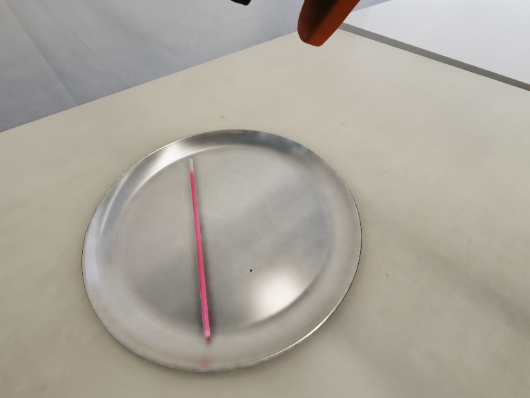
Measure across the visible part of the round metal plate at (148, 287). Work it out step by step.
Actual span ≈ 25.3 cm
Edge pixels: (95, 313), (347, 187)
Apparent span = √((347 - 95)² + (313 - 187)²) = 282 px
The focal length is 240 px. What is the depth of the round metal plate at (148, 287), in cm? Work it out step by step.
Distance from the camera = focal length · actual span / apparent span = 240 · 25.3 / 282 = 21.5 cm
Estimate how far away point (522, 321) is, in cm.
19.1
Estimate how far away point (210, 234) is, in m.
0.24
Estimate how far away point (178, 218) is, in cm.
24.7
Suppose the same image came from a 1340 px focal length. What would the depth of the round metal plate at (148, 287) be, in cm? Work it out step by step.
Distance from the camera = focal length · actual span / apparent span = 1340 · 25.3 / 282 = 120.2 cm
